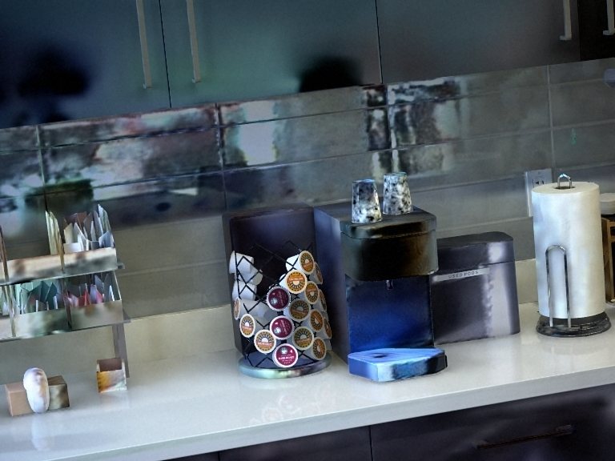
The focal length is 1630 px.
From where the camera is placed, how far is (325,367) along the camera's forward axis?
11.496ft

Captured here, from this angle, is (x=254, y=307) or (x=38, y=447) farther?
(x=254, y=307)

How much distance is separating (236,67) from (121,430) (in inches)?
30.17

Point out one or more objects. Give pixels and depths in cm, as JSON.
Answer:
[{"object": "paper towel roll", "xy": [580, 206], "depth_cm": 353.5}, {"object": "paper towel holder", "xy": [549, 320], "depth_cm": 363.9}, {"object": "speckled cup", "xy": [396, 187], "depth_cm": 343.1}, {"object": "box", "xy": [18, 395], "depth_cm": 336.5}, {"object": "drip tray", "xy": [424, 364], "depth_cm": 338.7}]

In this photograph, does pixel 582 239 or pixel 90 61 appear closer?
pixel 90 61

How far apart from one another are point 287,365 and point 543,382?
53.9cm

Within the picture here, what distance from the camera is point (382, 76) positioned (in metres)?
3.40

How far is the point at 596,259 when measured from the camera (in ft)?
11.73

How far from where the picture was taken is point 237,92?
10.912 feet

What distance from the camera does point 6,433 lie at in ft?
10.71

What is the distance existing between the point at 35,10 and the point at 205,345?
0.93 meters

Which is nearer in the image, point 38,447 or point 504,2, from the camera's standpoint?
point 38,447

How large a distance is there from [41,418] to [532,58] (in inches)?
50.48

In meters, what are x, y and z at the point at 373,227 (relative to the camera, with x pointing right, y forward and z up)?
(0.135, 3.318, 0.006)

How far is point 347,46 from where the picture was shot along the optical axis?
132.71 inches

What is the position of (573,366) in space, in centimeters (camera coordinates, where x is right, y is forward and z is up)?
(55.0, 336.8, -28.0)

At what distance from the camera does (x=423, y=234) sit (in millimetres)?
3353

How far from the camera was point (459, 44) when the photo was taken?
3.43 m
